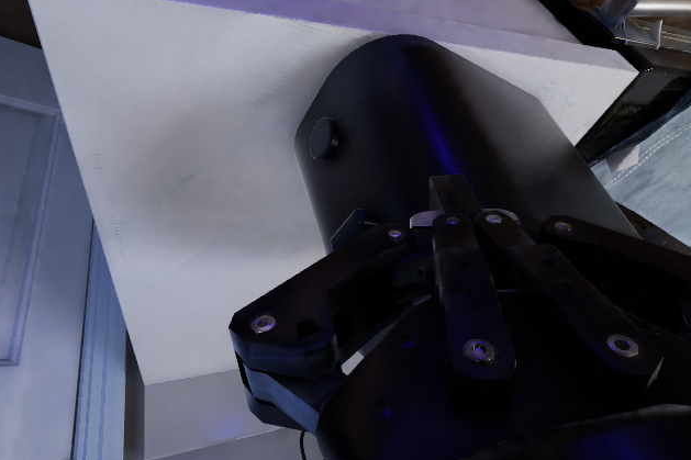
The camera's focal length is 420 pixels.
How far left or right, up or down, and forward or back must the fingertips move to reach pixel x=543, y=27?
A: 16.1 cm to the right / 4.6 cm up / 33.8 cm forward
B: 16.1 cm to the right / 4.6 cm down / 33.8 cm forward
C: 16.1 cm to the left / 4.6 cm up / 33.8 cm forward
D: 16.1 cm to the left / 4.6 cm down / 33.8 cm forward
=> A
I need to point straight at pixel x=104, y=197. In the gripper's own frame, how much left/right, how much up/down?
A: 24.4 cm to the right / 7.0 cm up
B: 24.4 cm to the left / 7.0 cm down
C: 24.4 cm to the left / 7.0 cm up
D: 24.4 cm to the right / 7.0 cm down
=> B
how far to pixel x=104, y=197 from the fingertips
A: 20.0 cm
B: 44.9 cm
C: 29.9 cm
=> C
